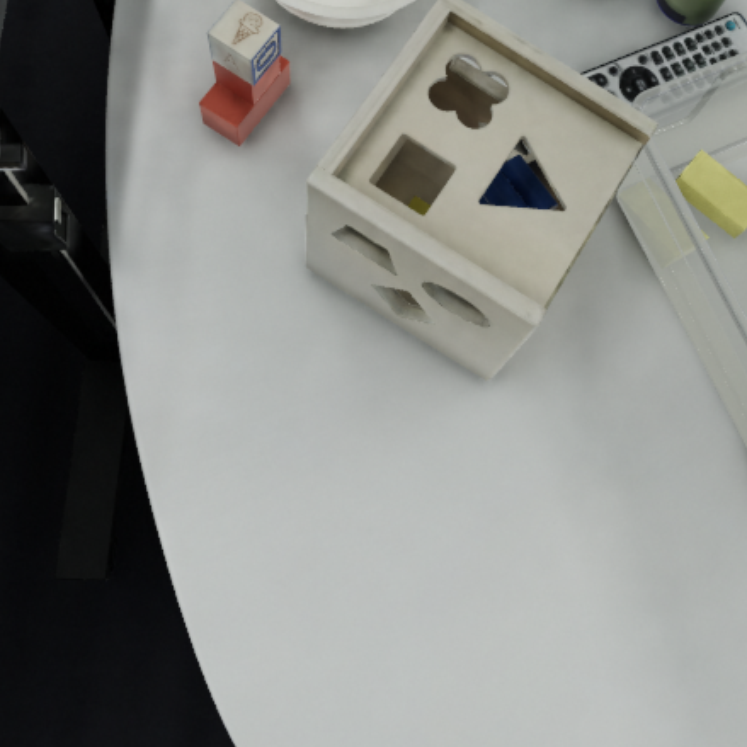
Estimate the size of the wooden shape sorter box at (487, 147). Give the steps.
Physical size ≈ 19.0 cm
Edges: (382, 315), (547, 53)
Size in the image = √((547 - 382)² + (315 - 53)²) = 310 px
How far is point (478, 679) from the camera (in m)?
0.590
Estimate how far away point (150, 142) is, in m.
0.643
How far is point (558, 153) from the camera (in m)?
0.547
